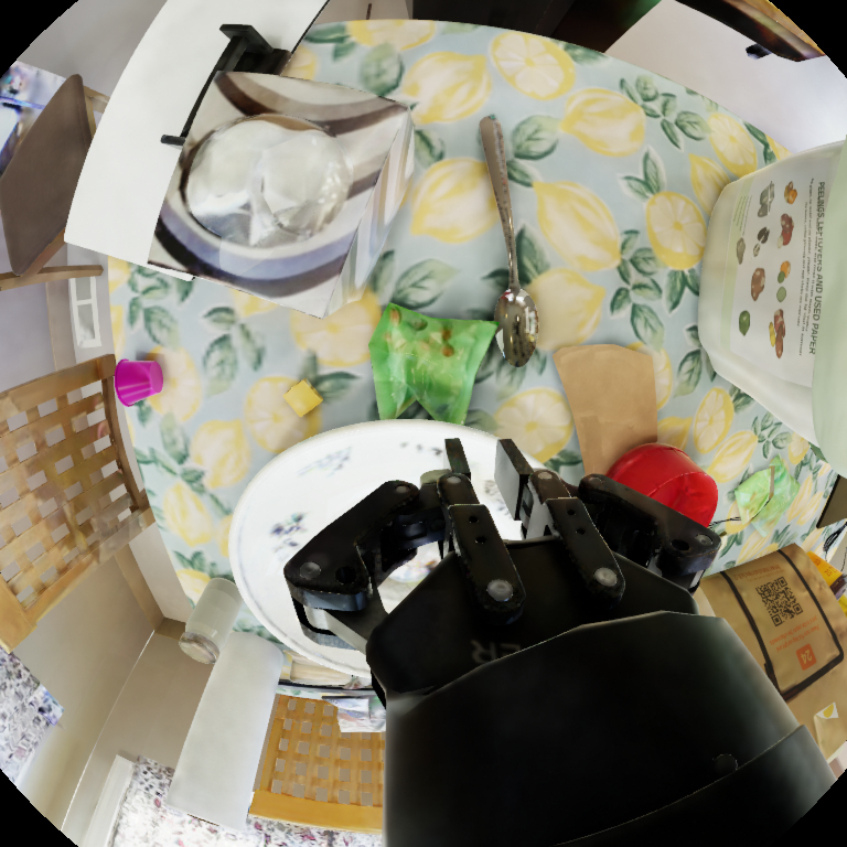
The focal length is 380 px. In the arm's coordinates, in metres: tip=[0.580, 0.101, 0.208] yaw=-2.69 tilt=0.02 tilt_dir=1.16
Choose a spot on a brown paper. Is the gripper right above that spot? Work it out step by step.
Brown paper: at (590, 384)
Where the gripper would land: (451, 383)
Gap right in the image: about 0.126 m
Gap up in the image: about -0.002 m
Image right, in the arm's axes = (cos(yaw), sin(yaw)) = (cos(-2.69), sin(-2.69)) = (-0.900, -0.436)
Image up, in the arm's axes = (-sin(yaw), cos(yaw)) = (0.436, -0.900)
Move = gap right * image right + gap up * image up = 0.126 * (-0.900, -0.436) + (-0.002) * (0.436, -0.900) = (-0.114, -0.053) m
Goal = tip + move = (0.580, 0.101) + (-0.114, -0.053) = (0.466, 0.048) m
Distance to move = sqrt((-0.114)^2 + (-0.053)^2) = 0.126 m
Lined up (within 0.02 m)? 0.126 >= 0.02, so no
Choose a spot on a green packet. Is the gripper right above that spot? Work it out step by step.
Green packet: at (407, 339)
Where the gripper would land: (451, 383)
Gap right in the image: about -0.035 m
Gap up in the image: about 0.034 m
Image right, in the arm's axes = (cos(yaw), sin(yaw)) = (cos(-2.69), sin(-2.69)) = (-0.900, -0.436)
Image up, in the arm's axes = (-sin(yaw), cos(yaw)) = (0.436, -0.900)
Move = gap right * image right + gap up * image up = -0.035 * (-0.900, -0.436) + 0.034 * (0.436, -0.900) = (0.046, -0.015) m
Goal = tip + move = (0.580, 0.101) + (0.046, -0.015) = (0.626, 0.086) m
Distance to move = sqrt(0.046^2 + (-0.015)^2) = 0.048 m
Lined up (within 0.02 m)? 0.048 >= 0.02, so no
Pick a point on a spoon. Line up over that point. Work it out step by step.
Spoon: at (516, 315)
Where the gripper would land: (451, 383)
Gap right in the image: about 0.053 m
Gap up in the image: about 0.053 m
Image right, in the arm's axes = (cos(yaw), sin(yaw)) = (cos(-2.69), sin(-2.69)) = (-0.900, -0.436)
Image up, in the arm's axes = (-sin(yaw), cos(yaw)) = (0.436, -0.900)
Move = gap right * image right + gap up * image up = 0.053 * (-0.900, -0.436) + 0.053 * (0.436, -0.900) = (-0.025, -0.071) m
Goal = tip + move = (0.580, 0.101) + (-0.025, -0.071) = (0.555, 0.030) m
Distance to move = sqrt((-0.025)^2 + (-0.071)^2) = 0.075 m
Lined up already (within 0.02 m)? 0.075 >= 0.02, so no
